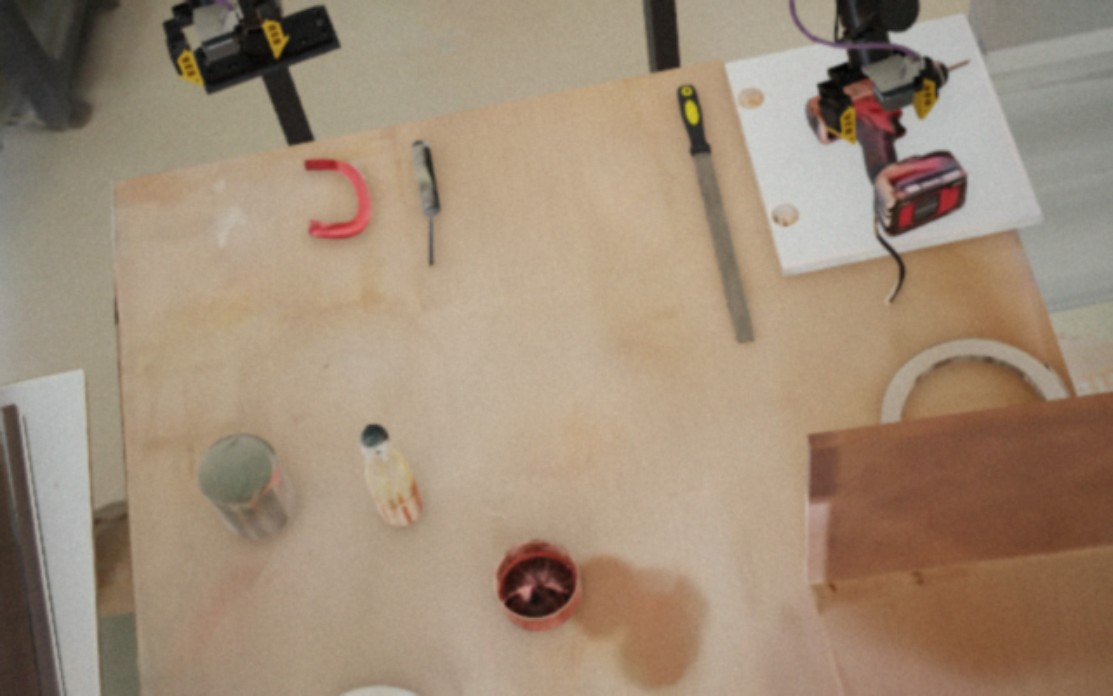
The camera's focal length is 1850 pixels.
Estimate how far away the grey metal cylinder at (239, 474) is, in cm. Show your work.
Physical size ≈ 14.1 cm
Opposite edges: (221, 438), (270, 535)
Apparent size = sqrt((270 - 221)^2 + (535 - 438)^2) = 109 px
Distance = focal length * physical size / apparent size = 1850 * 14.1 / 109 = 239.3 cm
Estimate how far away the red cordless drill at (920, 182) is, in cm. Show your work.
Physical size ≈ 12.2 cm
Opposite edges: (873, 192), (966, 174)
Apparent size = sqrt((966 - 873)^2 + (192 - 174)^2) = 95 px
Distance = focal length * physical size / apparent size = 1850 * 12.2 / 95 = 237.6 cm
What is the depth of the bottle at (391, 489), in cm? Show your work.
Physical size ≈ 5.4 cm
Opposite edges: (374, 496), (414, 480)
Apparent size = sqrt((414 - 374)^2 + (496 - 480)^2) = 43 px
Distance = focal length * physical size / apparent size = 1850 * 5.4 / 43 = 232.3 cm
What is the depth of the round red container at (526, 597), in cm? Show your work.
Physical size ≈ 11.3 cm
Opposite edges: (537, 539), (537, 631)
Apparent size = 631 - 539 = 92 px
Distance = focal length * physical size / apparent size = 1850 * 11.3 / 92 = 227.2 cm
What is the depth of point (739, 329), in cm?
242.6
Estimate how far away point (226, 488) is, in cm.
226.9
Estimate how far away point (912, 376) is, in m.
2.352
